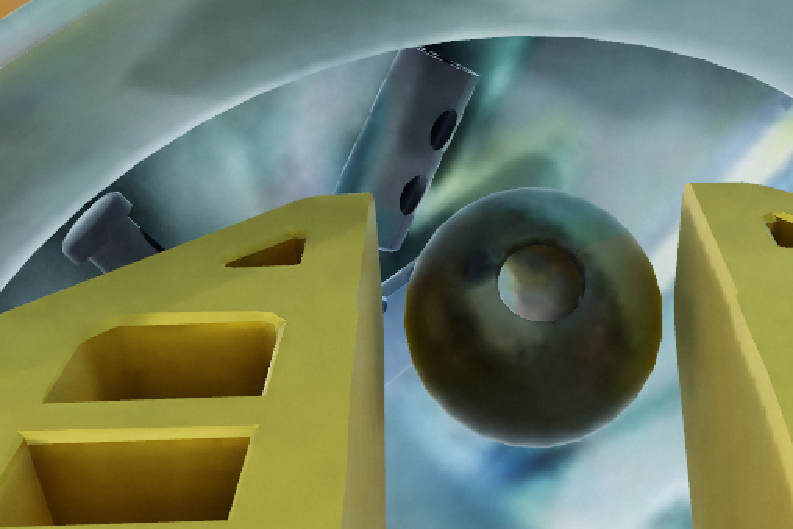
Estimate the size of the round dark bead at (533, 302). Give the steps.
True span ≈ 1.8 cm
Endpoints: (533, 187), (533, 447)
Span in pixels = 447 - 187 = 260 px
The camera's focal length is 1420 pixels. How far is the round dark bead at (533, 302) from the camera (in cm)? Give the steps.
Depth = focal length * true span / span in pixels = 1420 * 1.8 / 260 = 9.8 cm
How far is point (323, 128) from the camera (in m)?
0.136
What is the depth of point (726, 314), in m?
0.082
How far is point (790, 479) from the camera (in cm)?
6.3
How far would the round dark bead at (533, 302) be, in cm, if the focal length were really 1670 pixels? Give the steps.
Depth = focal length * true span / span in pixels = 1670 * 1.8 / 260 = 11.6 cm
